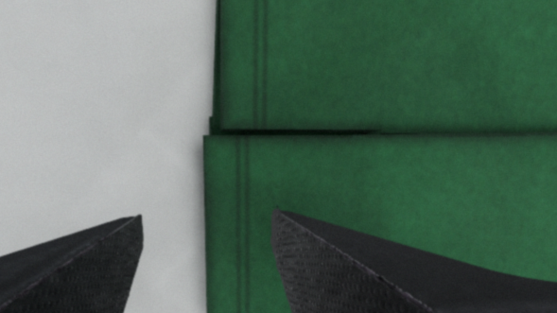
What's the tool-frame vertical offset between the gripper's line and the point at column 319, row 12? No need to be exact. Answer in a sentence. In the gripper frame, the vertical correction needed to align with the point at column 319, row 12 is 7 centimeters up.
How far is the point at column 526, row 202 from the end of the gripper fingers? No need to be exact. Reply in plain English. Straight-line range from the fingertips to the point at column 526, row 202: 14 centimeters.
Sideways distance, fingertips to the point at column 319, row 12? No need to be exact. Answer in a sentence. The lateral move that lines the hand up with the point at column 319, row 12 is 5 centimeters right.
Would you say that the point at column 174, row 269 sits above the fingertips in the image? No.
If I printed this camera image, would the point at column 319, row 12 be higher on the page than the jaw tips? Yes.
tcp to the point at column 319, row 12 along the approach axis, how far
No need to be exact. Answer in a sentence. Projected onto the approach axis, the distance from the fingertips to the point at column 319, row 12 comes to 5 centimeters.
